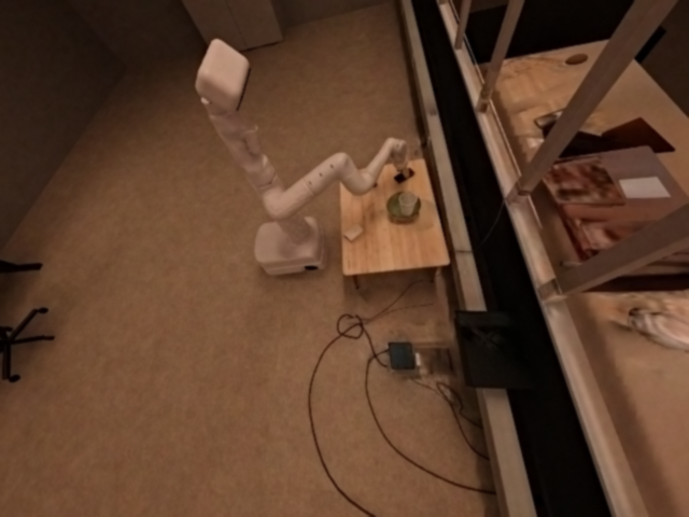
Which is closer to where the photo was taken from, the surface at (551, 503) or the surface at (277, 157)? -> the surface at (551, 503)
Need depth of the surface at (407, 386) from the camera. No need to be exact. -> approximately 1.5m
what is distance between the surface at (511, 469) and the surface at (231, 234)
No need to be exact. -> approximately 2.4m
distance from camera to the surface at (335, 235)? No need to be exact. -> approximately 2.1m
depth of the surface at (231, 234)
No need to be exact. -> approximately 2.3m
